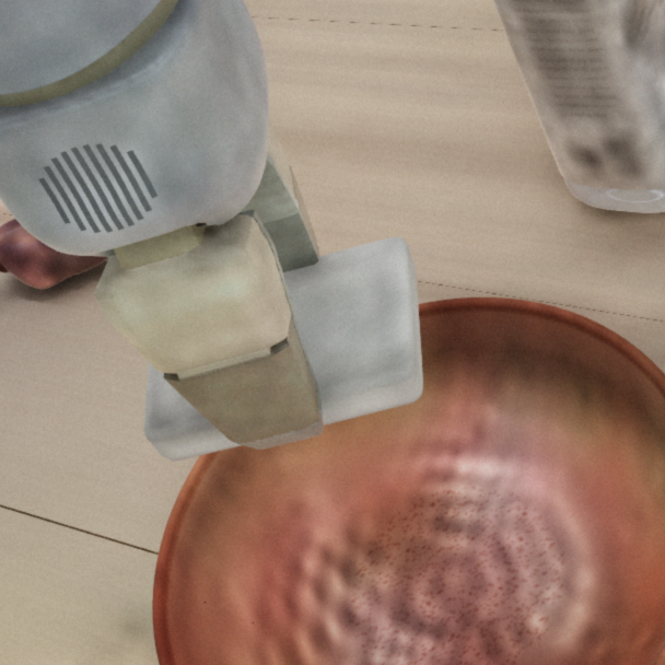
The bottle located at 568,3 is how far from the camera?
593 mm.
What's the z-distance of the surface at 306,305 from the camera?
545 mm.
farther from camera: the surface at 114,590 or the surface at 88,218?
The surface at 114,590.
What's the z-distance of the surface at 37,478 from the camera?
722 mm.
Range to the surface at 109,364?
749 mm.
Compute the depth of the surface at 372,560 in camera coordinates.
619 mm.
